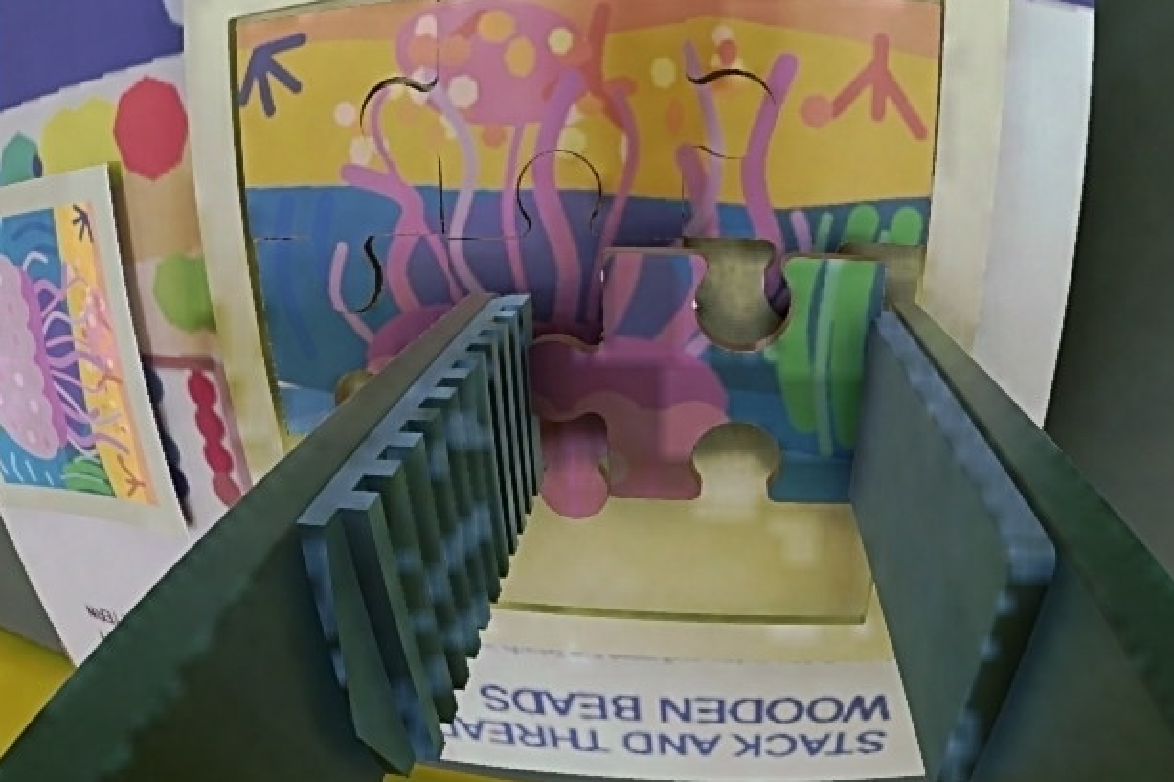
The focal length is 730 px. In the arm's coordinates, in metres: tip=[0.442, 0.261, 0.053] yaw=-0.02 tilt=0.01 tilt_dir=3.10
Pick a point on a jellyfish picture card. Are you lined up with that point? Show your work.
Jellyfish picture card: pixel (69, 395)
Spot straight below the gripper: (694, 359)
Error right in the picture: about -0.117 m
Error up in the picture: about -0.009 m
Picture right, in the arm's axes = (cos(yaw), sin(yaw)) = (cos(-0.02), sin(-0.02)) = (1.000, -0.020)
Picture up, in the arm's axes = (-sin(yaw), cos(yaw)) = (0.020, 1.000)
Move = error right * picture right + error up * picture up = -0.117 * (1.000, -0.020) + (-0.009) * (0.020, 1.000) = (-0.117, -0.007) m
Goal = tip + move = (0.442, 0.261) + (-0.117, -0.007) = (0.325, 0.254) m
Length of the move = sqrt((-0.117)^2 + (-0.007)^2) = 0.117 m
Lined up (within 0.02 m)? 0.117 >= 0.02, so no
